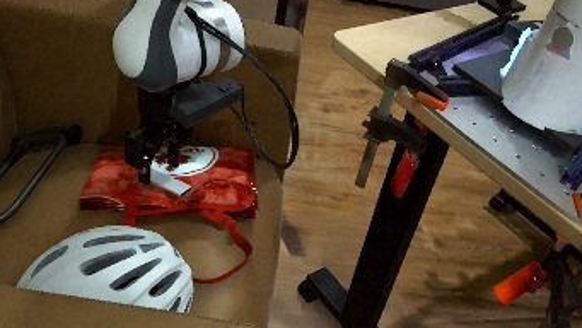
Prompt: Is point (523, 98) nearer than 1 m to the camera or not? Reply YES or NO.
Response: YES

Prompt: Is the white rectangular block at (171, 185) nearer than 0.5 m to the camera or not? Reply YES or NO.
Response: NO

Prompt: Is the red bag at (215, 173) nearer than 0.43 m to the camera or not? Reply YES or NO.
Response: NO

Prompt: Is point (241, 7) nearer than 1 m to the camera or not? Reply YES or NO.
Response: NO

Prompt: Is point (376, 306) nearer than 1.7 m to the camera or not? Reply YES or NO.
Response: YES

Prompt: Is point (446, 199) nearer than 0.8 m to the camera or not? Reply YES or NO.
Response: NO

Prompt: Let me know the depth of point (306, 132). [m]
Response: 2.02 m

